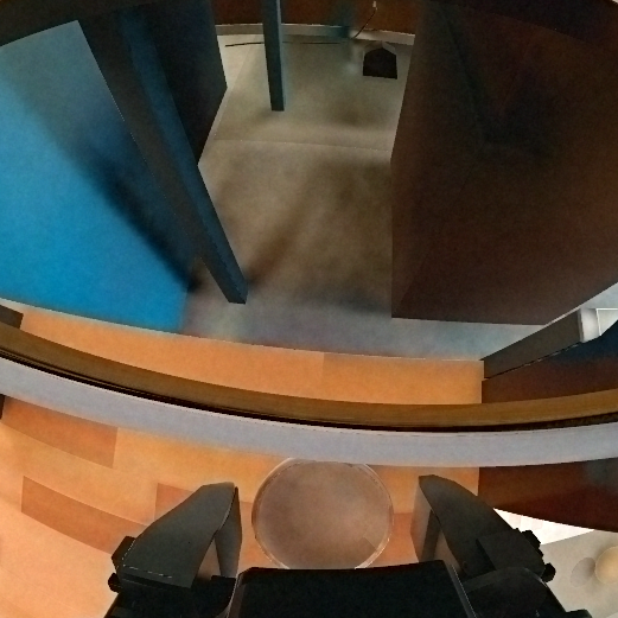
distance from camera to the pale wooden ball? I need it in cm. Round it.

18

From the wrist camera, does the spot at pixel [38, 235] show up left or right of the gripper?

left

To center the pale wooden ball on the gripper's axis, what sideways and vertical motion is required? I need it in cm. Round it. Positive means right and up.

(27, -21)

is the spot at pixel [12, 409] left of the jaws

yes

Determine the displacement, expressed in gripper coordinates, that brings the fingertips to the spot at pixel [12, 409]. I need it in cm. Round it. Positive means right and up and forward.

(-22, -3, 9)

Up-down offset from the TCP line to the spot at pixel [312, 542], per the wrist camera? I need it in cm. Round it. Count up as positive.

-3

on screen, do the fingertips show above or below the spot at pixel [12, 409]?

below

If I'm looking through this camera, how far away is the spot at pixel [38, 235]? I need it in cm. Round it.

34

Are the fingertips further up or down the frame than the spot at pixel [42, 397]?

down

